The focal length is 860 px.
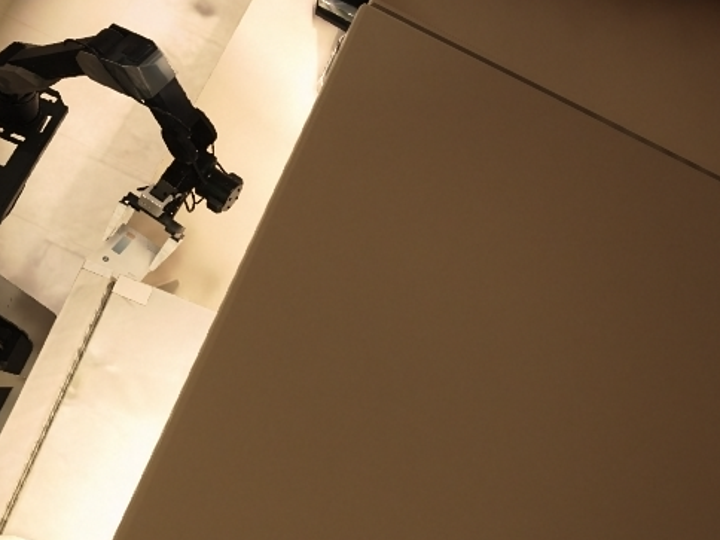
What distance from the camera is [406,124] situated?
62.2cm

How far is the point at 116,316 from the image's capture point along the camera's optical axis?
1.059m

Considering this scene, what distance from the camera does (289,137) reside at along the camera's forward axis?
183.2cm

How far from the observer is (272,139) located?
1.816 meters

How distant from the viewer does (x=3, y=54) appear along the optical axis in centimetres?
149.5

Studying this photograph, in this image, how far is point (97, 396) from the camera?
3.310 ft

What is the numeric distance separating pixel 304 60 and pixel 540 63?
1.311 meters

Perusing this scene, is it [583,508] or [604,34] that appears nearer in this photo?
[583,508]

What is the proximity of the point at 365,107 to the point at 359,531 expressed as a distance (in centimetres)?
29.3

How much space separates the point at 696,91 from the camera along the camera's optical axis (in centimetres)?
74.2

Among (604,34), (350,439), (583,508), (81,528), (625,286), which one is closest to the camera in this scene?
(350,439)

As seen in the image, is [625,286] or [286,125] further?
[286,125]

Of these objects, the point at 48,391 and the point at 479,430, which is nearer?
the point at 479,430

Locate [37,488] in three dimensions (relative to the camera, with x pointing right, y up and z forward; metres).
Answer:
(-0.360, -0.245, 0.943)

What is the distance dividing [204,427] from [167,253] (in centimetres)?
100.0

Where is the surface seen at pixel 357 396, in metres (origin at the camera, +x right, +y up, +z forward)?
(-0.002, -0.076, 0.518)

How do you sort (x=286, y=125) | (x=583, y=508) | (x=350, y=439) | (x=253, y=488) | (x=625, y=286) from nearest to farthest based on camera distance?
(x=253, y=488) → (x=350, y=439) → (x=583, y=508) → (x=625, y=286) → (x=286, y=125)

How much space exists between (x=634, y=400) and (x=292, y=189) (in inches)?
10.48

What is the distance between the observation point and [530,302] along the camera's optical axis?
0.591 meters

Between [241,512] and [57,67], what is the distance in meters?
1.131

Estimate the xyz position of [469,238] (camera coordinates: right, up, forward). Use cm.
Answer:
(7.5, 2.2, 59.7)

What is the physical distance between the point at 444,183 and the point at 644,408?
0.201 m

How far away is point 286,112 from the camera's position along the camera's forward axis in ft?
6.097
